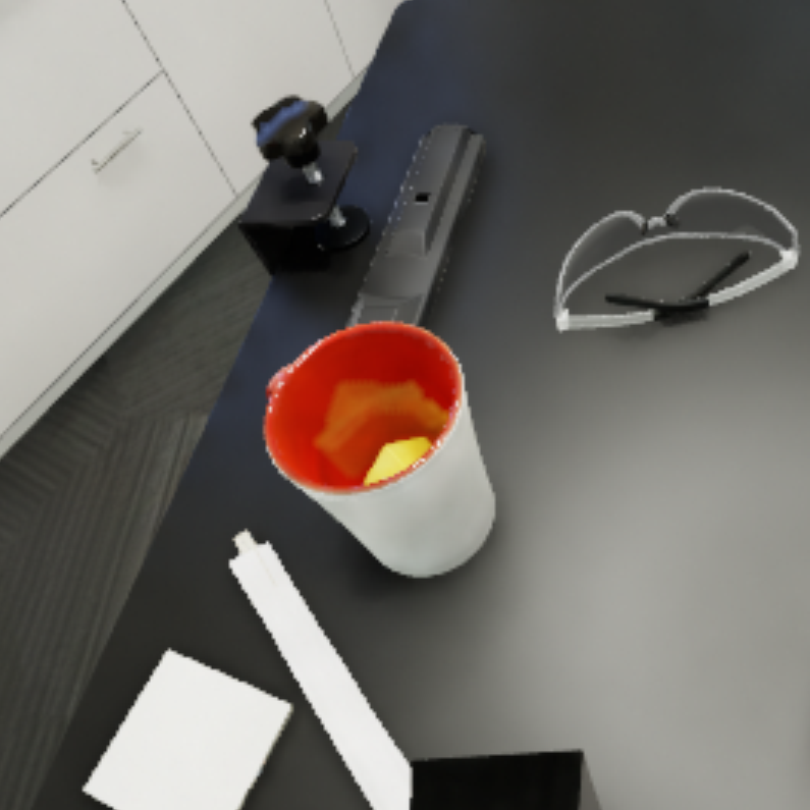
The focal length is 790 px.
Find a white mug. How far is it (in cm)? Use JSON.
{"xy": [340, 441], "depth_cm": 39.8}
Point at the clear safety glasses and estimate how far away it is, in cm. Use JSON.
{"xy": [713, 203], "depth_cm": 46.7}
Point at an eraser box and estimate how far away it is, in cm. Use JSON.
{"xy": [533, 799], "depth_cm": 23.3}
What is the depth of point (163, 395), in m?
1.680
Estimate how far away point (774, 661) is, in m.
0.361
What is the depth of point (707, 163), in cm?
52.0
